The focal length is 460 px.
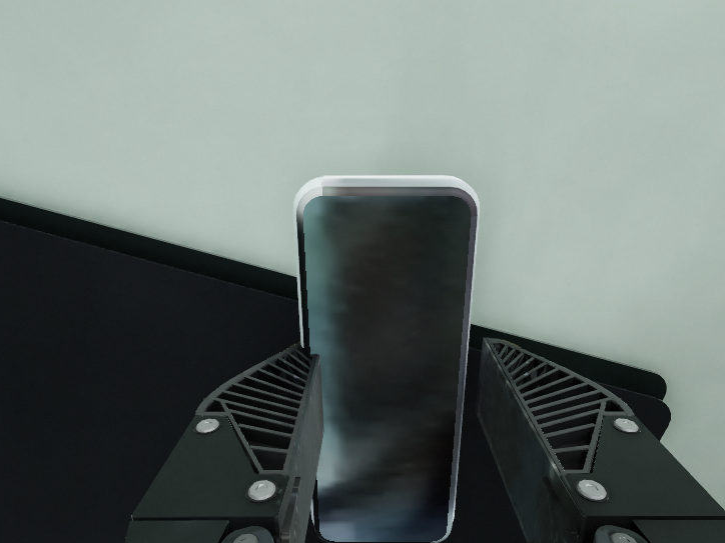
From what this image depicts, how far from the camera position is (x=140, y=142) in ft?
0.57

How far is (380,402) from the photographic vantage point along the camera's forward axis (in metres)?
0.13

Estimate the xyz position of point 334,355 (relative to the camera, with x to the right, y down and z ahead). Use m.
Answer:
(-0.007, 0.024, 0.128)

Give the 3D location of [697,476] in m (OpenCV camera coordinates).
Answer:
(0.165, 0.101, 0.217)

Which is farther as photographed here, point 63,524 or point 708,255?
point 63,524

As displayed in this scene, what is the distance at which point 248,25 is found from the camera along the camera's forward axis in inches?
6.33

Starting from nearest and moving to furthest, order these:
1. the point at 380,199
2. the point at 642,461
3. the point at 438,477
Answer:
1. the point at 642,461
2. the point at 380,199
3. the point at 438,477

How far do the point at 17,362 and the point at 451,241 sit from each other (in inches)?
7.10

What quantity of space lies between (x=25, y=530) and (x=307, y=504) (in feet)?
0.63

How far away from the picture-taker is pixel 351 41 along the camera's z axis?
16.2 cm

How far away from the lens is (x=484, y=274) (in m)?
0.19

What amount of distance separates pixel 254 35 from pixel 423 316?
11.3 centimetres

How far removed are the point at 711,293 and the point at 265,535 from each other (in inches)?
7.95

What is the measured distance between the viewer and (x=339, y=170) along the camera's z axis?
175mm

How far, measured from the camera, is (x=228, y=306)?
0.588ft

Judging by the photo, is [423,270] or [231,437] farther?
[423,270]

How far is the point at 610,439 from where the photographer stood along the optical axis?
0.09m

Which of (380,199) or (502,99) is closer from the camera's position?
(380,199)

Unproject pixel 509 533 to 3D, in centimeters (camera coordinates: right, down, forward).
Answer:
(7.0, 12.4, 21.0)

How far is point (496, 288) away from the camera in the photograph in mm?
188

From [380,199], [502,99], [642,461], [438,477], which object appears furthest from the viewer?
[502,99]

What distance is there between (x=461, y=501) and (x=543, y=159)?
152 millimetres
